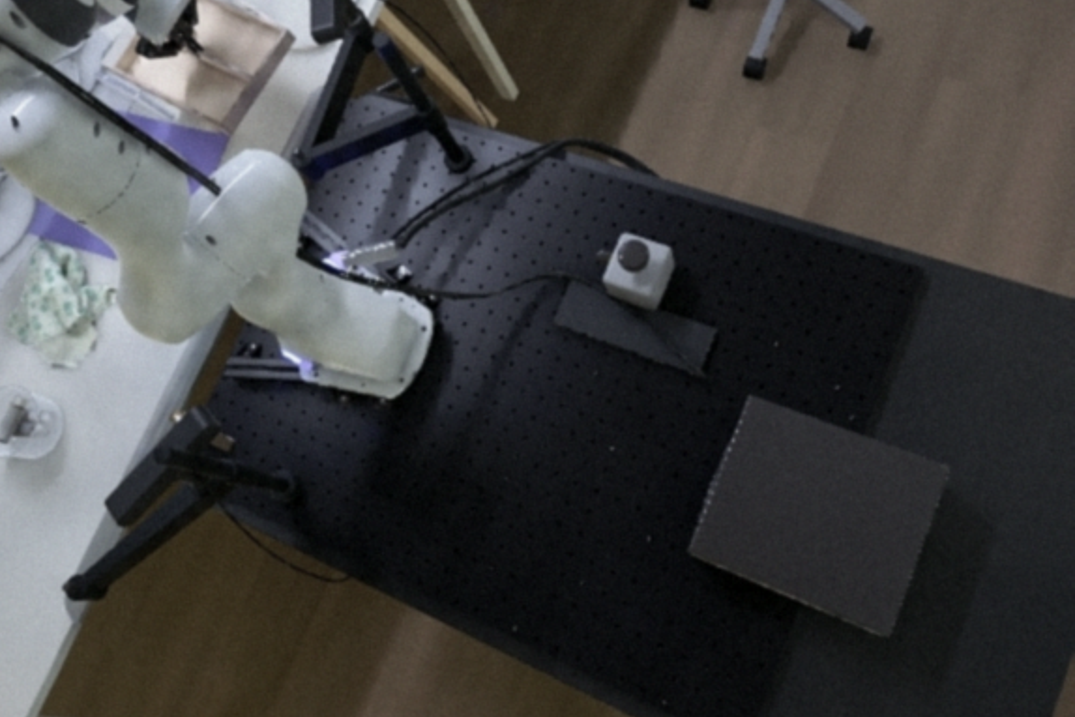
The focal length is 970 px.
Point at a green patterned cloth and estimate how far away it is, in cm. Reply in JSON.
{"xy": [55, 283], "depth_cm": 159.9}
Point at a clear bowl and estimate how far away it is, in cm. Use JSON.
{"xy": [45, 412], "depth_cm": 154.5}
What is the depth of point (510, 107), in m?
2.33
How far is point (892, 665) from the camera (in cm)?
116.8
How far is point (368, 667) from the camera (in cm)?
208.3
